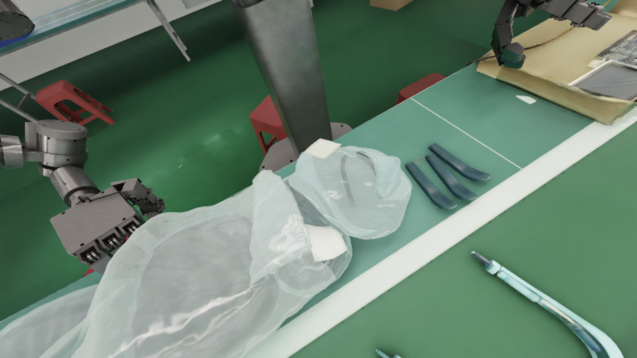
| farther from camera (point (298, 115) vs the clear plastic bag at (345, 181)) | Point (298, 115) |
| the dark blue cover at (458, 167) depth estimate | 41.2 centimeters |
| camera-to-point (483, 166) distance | 41.4 centimeters |
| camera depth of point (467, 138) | 45.7 centimeters |
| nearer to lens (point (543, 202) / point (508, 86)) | Point (543, 202) |
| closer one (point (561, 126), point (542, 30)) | Point (561, 126) |
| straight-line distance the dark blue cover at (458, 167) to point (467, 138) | 9.6 centimeters |
